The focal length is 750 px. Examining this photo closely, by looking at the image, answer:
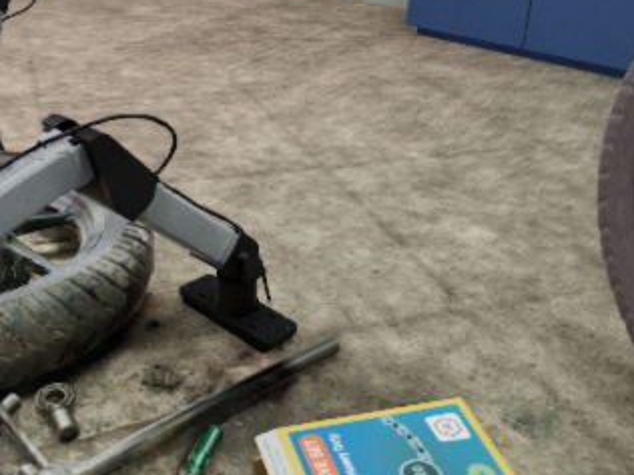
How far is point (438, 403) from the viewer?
95.3 centimetres

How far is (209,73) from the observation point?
235.3 centimetres

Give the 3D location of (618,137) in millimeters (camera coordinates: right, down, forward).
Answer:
(370, -127, 956)

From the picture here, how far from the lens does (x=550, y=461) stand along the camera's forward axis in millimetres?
957

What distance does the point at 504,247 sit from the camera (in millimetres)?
1436

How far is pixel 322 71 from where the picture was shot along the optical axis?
8.025ft

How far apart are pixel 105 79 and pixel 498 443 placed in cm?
169.7

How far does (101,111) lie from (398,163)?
81.2 centimetres

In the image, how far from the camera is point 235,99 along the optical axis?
2.130 meters

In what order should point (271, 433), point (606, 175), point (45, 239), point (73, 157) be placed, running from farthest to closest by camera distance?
1. point (45, 239)
2. point (606, 175)
3. point (271, 433)
4. point (73, 157)

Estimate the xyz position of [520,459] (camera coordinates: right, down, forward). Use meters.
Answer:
(0.240, 0.263, 0.956)

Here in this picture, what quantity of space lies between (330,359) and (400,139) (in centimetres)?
94.2

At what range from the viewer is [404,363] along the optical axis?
1102 mm

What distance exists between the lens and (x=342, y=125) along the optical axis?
198.5 cm

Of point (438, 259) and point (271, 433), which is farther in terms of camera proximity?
point (438, 259)

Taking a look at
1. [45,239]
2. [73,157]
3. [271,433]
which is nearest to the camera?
[73,157]

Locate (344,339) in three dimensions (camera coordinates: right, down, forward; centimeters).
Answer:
(3.7, 14.8, 114.1)

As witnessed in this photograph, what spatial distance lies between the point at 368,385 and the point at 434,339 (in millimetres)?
158

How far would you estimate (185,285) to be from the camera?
1.191m

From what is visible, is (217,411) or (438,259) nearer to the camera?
(217,411)

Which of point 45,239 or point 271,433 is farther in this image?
point 45,239

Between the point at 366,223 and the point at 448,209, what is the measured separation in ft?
0.632

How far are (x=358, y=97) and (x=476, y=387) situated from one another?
4.280 feet
